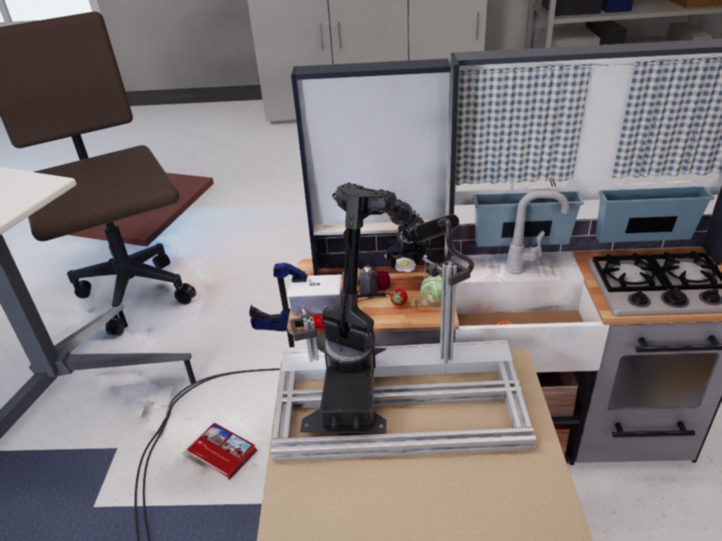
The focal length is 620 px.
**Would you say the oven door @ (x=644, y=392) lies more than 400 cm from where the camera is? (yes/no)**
no

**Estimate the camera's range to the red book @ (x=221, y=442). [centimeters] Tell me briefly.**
Depth: 180 cm.

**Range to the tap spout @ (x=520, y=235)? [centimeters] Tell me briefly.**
148 cm, roughly.

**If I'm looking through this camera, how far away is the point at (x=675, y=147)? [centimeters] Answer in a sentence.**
The point at (x=675, y=147) sits about 142 cm away.

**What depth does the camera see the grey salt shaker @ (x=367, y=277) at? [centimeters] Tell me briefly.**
Around 147 cm.

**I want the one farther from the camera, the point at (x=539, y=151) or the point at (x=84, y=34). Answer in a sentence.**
That would be the point at (x=84, y=34).

